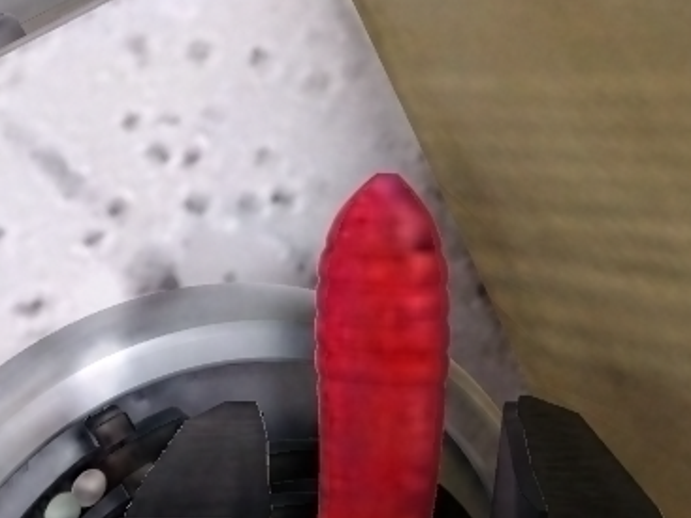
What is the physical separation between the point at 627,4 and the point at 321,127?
0.085 meters

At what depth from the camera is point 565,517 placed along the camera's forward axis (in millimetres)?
166

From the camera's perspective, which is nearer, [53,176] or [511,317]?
[53,176]

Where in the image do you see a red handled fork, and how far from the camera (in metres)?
(392, 370), 0.202 metres

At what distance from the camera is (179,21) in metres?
0.229

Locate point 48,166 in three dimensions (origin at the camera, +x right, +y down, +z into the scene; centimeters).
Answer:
(-4.9, -1.5, 22.4)

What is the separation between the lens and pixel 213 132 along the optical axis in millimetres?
234

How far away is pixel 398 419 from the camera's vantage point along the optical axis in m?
0.203

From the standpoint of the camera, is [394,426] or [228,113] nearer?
[394,426]

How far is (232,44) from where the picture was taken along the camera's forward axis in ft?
0.766

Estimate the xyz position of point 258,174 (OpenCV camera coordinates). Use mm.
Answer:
(-15, -15, 239)

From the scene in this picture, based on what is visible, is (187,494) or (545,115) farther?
(545,115)

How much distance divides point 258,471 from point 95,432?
5.0cm

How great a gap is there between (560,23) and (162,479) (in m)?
0.080

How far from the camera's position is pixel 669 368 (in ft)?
0.691

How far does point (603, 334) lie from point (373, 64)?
6.3 cm

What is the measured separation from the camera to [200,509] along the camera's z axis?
17.0cm

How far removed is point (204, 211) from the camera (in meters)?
0.236
